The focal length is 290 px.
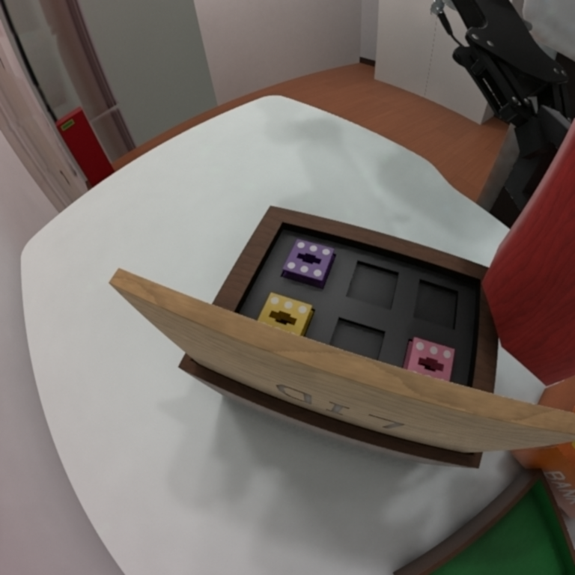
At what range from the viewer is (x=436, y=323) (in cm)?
15.6

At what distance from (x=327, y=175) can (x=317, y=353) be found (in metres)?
0.33

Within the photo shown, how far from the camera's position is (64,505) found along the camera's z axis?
0.14 meters

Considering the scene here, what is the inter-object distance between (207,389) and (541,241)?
0.785ft

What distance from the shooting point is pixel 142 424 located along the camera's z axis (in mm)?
204

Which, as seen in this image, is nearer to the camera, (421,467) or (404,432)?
(404,432)

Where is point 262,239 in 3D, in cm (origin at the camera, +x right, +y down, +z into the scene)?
(-1.6, -3.1, 18.4)

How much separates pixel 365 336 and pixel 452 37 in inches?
10.16

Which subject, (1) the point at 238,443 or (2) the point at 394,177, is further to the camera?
(2) the point at 394,177

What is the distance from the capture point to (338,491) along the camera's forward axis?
0.17m

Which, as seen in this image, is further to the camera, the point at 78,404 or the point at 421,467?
the point at 78,404

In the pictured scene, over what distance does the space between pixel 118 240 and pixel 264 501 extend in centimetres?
32.8

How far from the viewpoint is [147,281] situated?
0.07m

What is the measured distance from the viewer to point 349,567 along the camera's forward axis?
0.14 m

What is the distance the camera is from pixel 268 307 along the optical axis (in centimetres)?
15.9

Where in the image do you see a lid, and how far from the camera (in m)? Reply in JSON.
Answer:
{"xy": [243, 341], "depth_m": 0.064}

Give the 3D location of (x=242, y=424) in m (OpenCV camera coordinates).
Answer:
(-0.035, 0.106, 0.202)

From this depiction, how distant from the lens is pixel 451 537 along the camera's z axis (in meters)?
0.13
